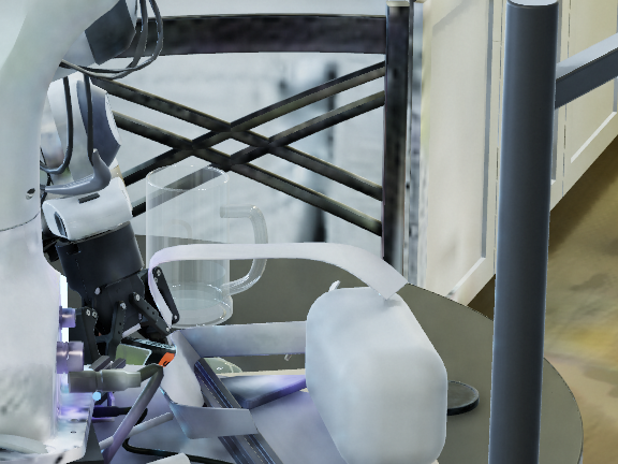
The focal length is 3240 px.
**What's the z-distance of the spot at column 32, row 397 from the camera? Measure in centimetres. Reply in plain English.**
The spot at column 32, row 397 is at a depth of 224 cm.

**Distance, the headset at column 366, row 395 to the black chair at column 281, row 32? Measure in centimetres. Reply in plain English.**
Going straight from the headset at column 366, row 395 to the black chair at column 281, row 32 covers 177 cm.

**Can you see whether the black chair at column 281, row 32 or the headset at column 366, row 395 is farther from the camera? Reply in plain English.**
Between the black chair at column 281, row 32 and the headset at column 366, row 395, the one lying at greater depth is the black chair.

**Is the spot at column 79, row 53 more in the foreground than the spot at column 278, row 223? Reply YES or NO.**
YES

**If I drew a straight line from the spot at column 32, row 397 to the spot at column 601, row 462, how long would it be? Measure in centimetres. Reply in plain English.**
The distance from the spot at column 32, row 397 to the spot at column 601, row 462 is 275 cm.

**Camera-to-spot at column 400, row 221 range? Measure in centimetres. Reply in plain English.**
Relative to the camera, the spot at column 400, row 221 sits at a depth of 409 cm.

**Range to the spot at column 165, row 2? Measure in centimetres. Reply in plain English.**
The spot at column 165, row 2 sits 490 cm from the camera.

